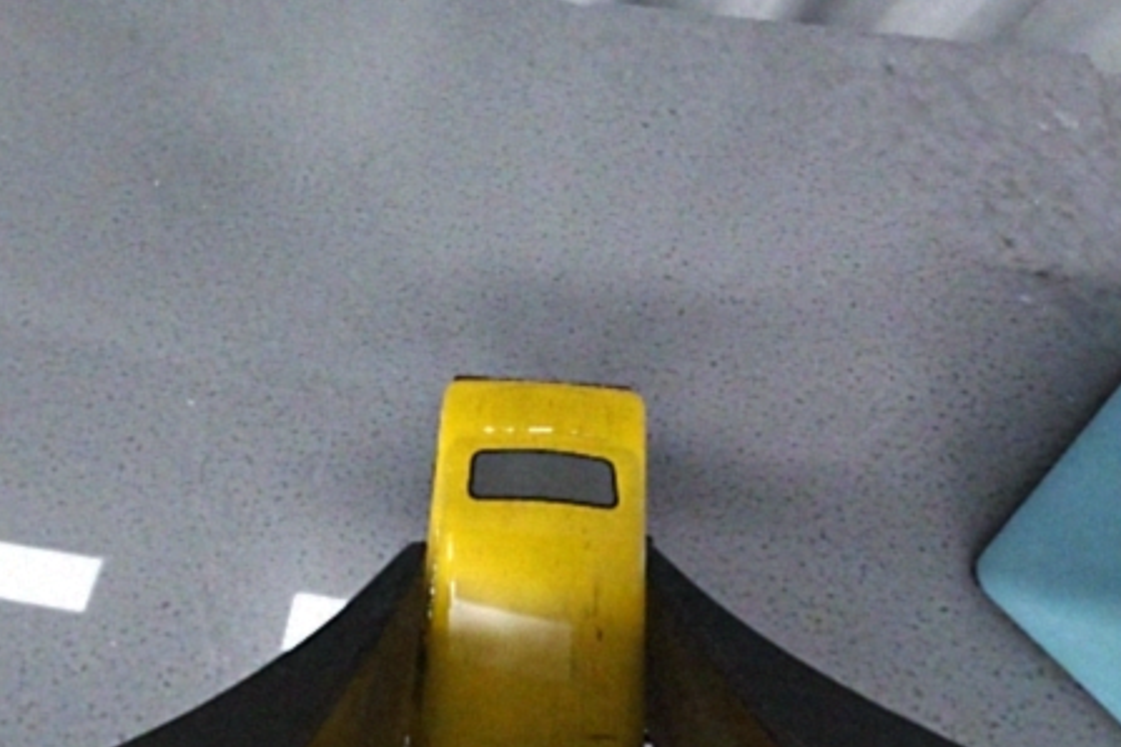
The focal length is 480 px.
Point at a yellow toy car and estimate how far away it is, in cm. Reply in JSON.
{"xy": [517, 680], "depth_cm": 7.0}
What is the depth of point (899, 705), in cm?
17.7
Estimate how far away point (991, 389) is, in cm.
21.1
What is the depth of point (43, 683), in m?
0.183
